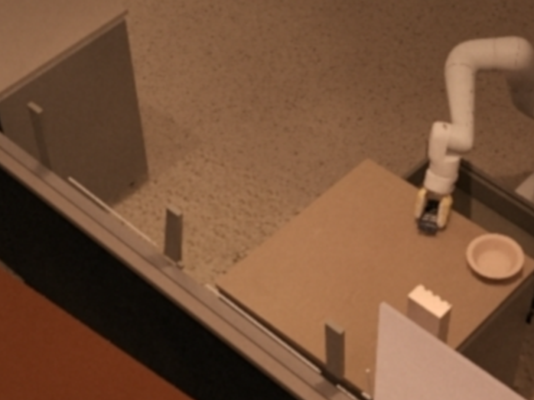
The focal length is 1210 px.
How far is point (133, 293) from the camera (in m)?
3.864
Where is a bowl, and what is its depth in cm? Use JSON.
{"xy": [495, 257], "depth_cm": 347.4}
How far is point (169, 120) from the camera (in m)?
5.196
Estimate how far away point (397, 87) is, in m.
5.272
